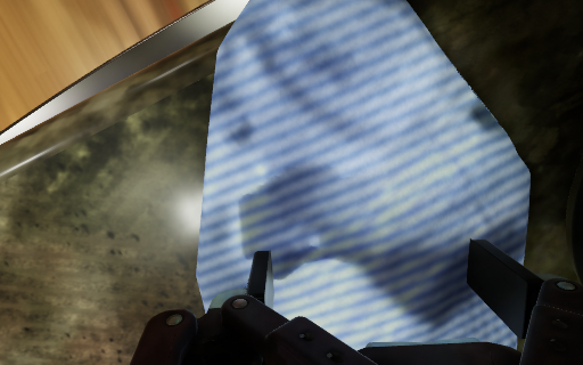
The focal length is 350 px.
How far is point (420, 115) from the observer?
0.500ft

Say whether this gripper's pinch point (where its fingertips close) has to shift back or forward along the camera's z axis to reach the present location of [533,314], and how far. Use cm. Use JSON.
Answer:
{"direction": "back", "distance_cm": 7.7}

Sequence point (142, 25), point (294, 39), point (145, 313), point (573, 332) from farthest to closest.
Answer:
point (142, 25) > point (145, 313) > point (294, 39) > point (573, 332)

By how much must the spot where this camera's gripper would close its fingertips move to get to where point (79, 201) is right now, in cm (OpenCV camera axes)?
(-13.9, -2.4, 0.7)

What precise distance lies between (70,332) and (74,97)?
135mm

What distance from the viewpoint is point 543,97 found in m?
0.16

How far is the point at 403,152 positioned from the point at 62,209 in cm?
16.6

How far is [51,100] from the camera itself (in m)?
0.21

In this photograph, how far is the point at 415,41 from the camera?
5.79 inches

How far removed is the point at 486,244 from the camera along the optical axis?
14.3 cm

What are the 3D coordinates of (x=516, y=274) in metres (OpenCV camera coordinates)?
(0.077, 0.032, 0.121)

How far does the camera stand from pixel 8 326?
190 mm

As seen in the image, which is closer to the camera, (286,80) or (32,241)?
(286,80)

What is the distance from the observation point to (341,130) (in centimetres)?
14.8

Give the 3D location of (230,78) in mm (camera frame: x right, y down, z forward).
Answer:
(-26, -44, 147)

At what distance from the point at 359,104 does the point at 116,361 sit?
0.19 m

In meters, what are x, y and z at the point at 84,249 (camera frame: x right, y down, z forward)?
(-0.105, 0.034, 0.179)

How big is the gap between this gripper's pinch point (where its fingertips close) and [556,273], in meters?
0.10

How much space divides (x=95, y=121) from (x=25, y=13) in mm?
1167

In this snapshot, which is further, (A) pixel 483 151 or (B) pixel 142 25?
(B) pixel 142 25

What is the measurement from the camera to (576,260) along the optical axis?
0.533ft

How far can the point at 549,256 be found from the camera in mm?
178

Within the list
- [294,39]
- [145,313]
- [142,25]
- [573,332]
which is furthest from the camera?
[142,25]

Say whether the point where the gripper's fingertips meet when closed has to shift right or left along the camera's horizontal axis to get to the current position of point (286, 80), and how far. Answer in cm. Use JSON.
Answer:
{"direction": "left", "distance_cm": 3.6}

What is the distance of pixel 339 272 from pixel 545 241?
4.22 inches

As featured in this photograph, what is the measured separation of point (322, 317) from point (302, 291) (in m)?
0.02

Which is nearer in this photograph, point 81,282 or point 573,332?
point 573,332
